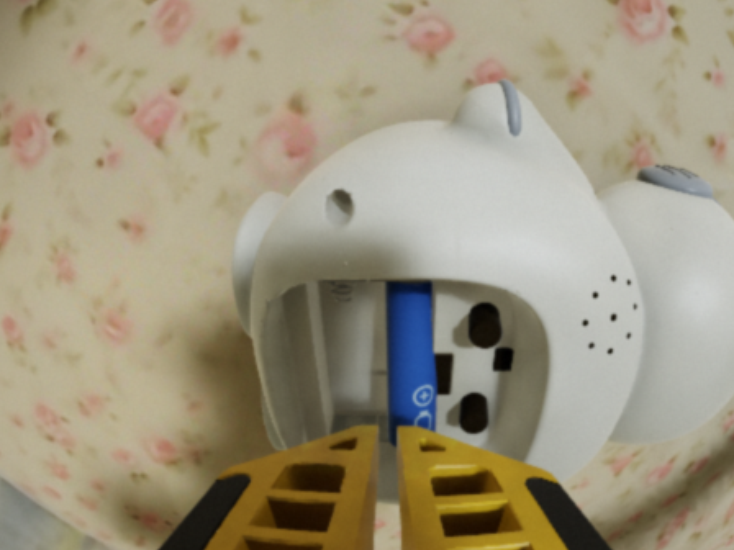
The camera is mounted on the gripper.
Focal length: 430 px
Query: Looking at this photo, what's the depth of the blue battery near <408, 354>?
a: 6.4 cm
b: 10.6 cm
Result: b
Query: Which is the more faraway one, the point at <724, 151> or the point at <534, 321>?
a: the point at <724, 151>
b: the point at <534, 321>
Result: a
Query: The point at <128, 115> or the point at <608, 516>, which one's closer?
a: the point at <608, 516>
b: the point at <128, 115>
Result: b
